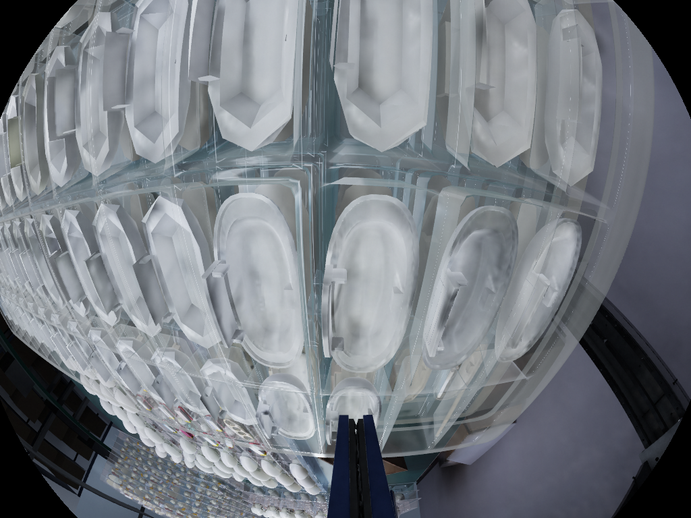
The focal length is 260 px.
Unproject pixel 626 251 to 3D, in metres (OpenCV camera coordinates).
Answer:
(0.891, -0.025, 0.460)

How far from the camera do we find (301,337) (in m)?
0.078

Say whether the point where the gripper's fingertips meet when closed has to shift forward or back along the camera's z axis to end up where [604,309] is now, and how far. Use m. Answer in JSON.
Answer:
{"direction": "forward", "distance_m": 0.316}

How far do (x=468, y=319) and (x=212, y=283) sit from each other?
8.4 centimetres

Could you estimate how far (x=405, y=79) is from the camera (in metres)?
0.053

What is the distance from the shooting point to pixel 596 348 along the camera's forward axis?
43.2 cm

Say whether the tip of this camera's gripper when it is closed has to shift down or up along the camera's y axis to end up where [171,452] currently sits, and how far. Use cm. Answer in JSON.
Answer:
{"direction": "down", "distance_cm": 33.4}

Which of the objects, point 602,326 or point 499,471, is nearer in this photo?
point 602,326

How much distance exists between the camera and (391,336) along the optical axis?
0.080 meters

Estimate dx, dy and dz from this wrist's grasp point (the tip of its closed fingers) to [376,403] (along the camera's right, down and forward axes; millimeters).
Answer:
(10, -11, 12)

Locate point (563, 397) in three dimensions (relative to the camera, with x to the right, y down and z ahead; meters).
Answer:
(0.919, 0.585, 0.693)

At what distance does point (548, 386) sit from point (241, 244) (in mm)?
1338

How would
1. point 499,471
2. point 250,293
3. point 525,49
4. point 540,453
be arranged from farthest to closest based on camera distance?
point 499,471, point 540,453, point 250,293, point 525,49

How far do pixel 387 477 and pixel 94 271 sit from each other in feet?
2.136

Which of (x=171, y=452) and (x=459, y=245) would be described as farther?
(x=171, y=452)

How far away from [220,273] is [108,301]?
7.0 cm

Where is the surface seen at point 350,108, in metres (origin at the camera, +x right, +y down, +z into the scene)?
(0.001, -0.034, 0.052)

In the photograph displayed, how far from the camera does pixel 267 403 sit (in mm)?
103

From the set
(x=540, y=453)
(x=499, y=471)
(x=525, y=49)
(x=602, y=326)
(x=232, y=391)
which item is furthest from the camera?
(x=499, y=471)

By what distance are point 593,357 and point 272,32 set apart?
839mm

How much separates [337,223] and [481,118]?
49 millimetres

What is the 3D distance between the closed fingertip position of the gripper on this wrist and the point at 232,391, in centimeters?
7.4

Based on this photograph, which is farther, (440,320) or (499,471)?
(499,471)

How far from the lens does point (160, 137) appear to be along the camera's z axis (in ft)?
0.174

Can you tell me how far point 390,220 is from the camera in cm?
6.1

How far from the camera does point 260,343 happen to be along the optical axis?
0.084 metres

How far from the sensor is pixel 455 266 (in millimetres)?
76
